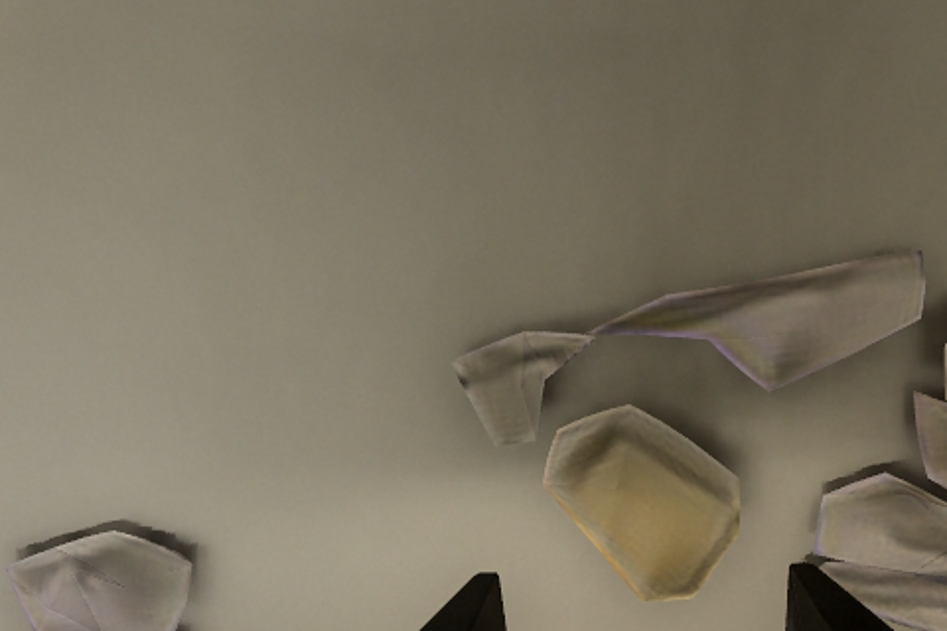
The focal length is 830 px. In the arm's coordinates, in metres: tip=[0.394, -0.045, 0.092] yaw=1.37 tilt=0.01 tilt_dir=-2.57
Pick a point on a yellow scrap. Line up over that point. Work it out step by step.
Yellow scrap: at (600, 484)
Spot straight below the gripper: (640, 511)
Error right in the picture ≈ -0.006 m
Error up in the picture ≈ 0.005 m
Picture right, in the arm's axes = (cos(yaw), sin(yaw)) = (cos(1.37), sin(1.37)) = (0.199, 0.980)
Picture up, in the arm's axes = (-sin(yaw), cos(yaw)) = (-0.980, 0.199)
Move = error right * picture right + error up * picture up = -0.006 * (0.199, 0.980) + 0.005 * (-0.980, 0.199) = (-0.006, -0.005) m
New position = tip + move = (0.394, -0.045) + (-0.006, -0.005) = (0.388, -0.050) m
Distance to move = sqrt((-0.006)^2 + (-0.005)^2) = 0.008 m
Lined up before moving (within 0.02 m)? 0.008 < 0.02, so yes
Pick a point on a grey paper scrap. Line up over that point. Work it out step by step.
Grey paper scrap: at (506, 395)
Spot straight below the gripper: (640, 511)
Error right in the picture ≈ -0.019 m
Error up in the picture ≈ 0.022 m
Picture right, in the arm's axes = (cos(yaw), sin(yaw)) = (cos(1.37), sin(1.37)) = (0.199, 0.980)
Picture up, in the arm's axes = (-sin(yaw), cos(yaw)) = (-0.980, 0.199)
Move = error right * picture right + error up * picture up = -0.019 * (0.199, 0.980) + 0.022 * (-0.980, 0.199) = (-0.025, -0.014) m
New position = tip + move = (0.394, -0.045) + (-0.025, -0.014) = (0.369, -0.059) m
Distance to move = sqrt((-0.025)^2 + (-0.014)^2) = 0.029 m
Lined up before moving (within 0.02 m)? 0.029 >= 0.02, so no
